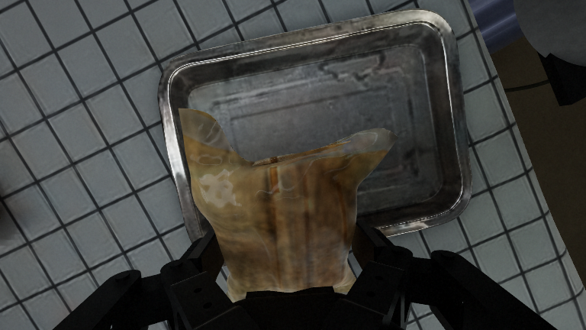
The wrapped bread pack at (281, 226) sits 10.7 cm from the camera.
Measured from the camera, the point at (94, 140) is 21.5 cm away.
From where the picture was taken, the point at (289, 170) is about 10.2 cm away.
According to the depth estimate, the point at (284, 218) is 10.4 cm from the camera.
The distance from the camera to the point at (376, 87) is 20.9 cm.
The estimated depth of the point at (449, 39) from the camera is 19.4 cm.
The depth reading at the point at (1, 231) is 22.2 cm.
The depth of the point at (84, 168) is 21.7 cm.
